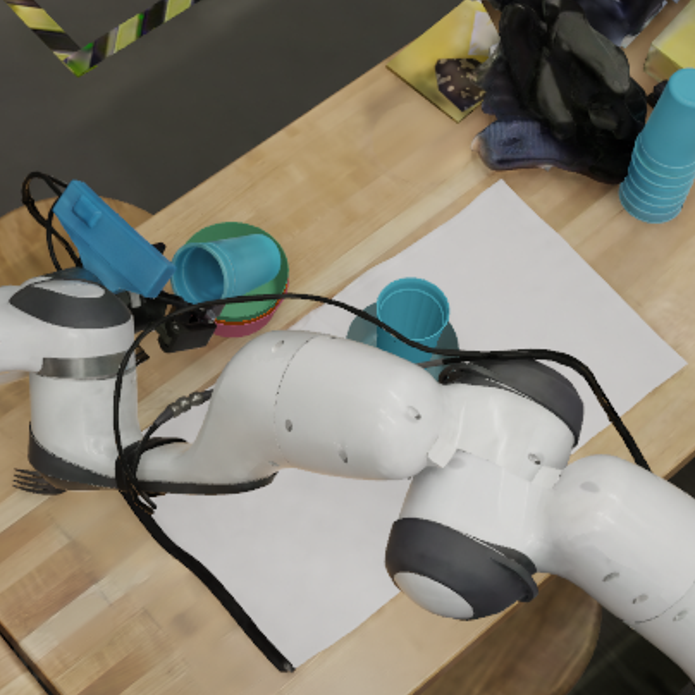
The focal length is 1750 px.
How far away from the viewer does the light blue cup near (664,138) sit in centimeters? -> 190 centimetres
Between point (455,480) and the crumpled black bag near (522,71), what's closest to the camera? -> point (455,480)
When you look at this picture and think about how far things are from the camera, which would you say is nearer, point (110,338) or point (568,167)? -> point (110,338)
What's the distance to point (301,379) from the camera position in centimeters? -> 134 centimetres
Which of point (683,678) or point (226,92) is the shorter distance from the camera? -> point (683,678)
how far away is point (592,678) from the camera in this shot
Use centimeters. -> 281 centimetres
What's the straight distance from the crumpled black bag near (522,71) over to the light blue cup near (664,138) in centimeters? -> 22 centimetres
